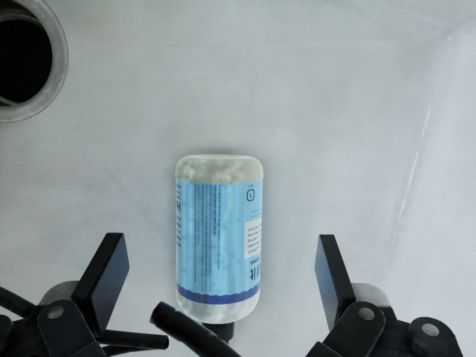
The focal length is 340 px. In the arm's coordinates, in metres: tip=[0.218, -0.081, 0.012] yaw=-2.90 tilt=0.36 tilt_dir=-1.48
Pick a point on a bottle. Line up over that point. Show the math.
Bottle: pixel (206, 274)
Going straight down, the gripper lands at: (219, 205)
Offset right in the picture ≈ -0.009 m
Offset up in the picture ≈ -0.050 m
Picture right, in the arm's axes = (cos(yaw), sin(yaw)) = (cos(-2.90), sin(-2.90)) = (-0.971, -0.239)
Picture up, in the arm's axes = (-sin(yaw), cos(yaw)) = (0.239, -0.971)
Move = offset right × picture right + offset up × picture up = -0.009 × (-0.971, -0.239) + (-0.050) × (0.239, -0.971) = (-0.003, 0.051) m
Target = tip + move = (0.218, -0.081) + (-0.003, 0.051) = (0.215, -0.030) m
Length of the move = √((-0.003)² + 0.051²) = 0.051 m
Lined up to begin with (within 0.02 m)? 0.051 ≥ 0.02, so no
